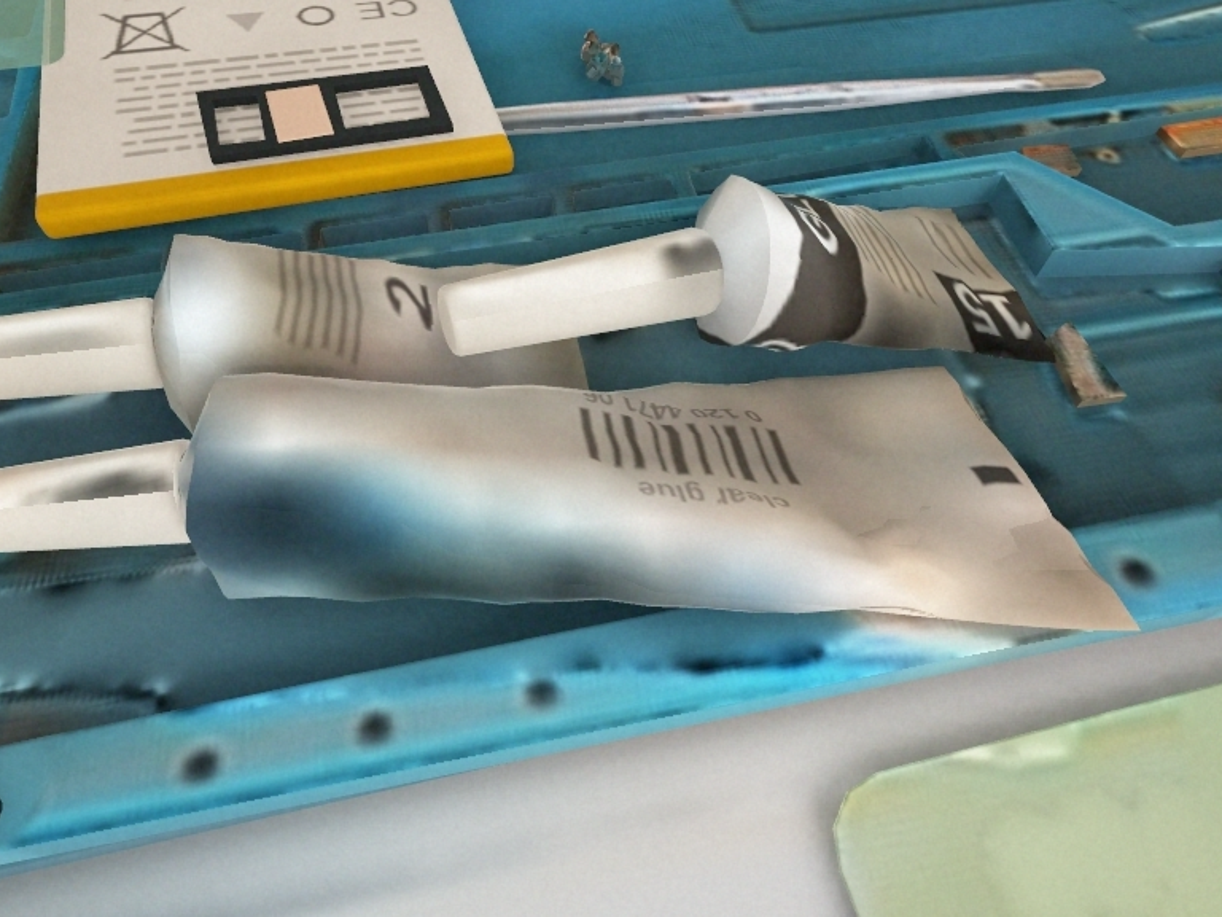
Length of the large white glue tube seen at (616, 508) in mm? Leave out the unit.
83

